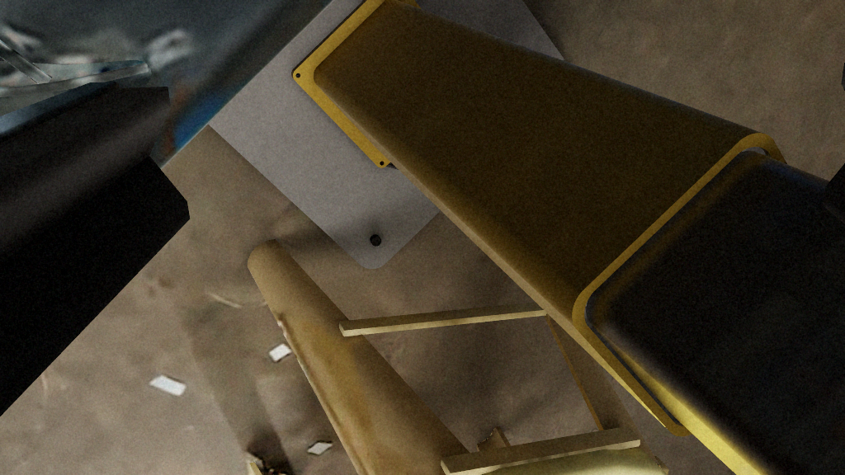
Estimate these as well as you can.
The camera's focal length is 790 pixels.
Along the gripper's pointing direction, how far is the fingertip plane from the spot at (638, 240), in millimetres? 303 millimetres in the pointing direction.
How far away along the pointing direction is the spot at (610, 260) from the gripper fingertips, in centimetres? 30.0 centimetres forward.
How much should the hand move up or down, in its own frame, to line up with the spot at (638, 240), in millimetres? You'd move 144 millimetres down.
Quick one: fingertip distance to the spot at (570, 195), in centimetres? I'd put it at 40.4 centimetres.
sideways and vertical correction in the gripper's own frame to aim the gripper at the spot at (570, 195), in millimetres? Shift 61 millimetres right and 142 millimetres down.
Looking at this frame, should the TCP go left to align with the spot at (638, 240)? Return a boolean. False
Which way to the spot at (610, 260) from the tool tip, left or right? Right, no doubt.
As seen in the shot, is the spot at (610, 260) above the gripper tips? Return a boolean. False.
